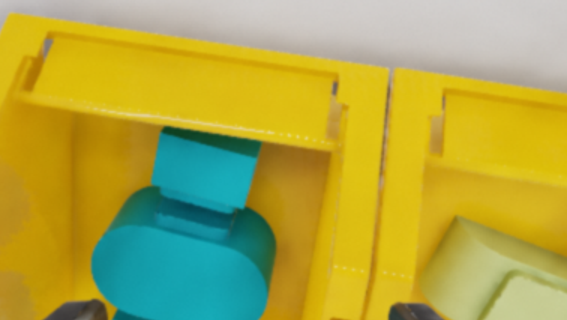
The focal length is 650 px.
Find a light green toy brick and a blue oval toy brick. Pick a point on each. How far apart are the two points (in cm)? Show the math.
Light green toy brick: at (548, 290), depth ≈ 22.0 cm
Blue oval toy brick: at (191, 248), depth ≈ 22.3 cm
Gap across the image ≈ 12.2 cm
Depth gap = 22.3 - 22.0 = 0.3 cm
Straight-line distance = √(gap across the image² + depth gap²) = √(12.2² + 0.3²) = 12.2 cm
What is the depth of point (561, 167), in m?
0.18
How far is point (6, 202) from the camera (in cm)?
20.2
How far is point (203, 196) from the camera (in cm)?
21.3
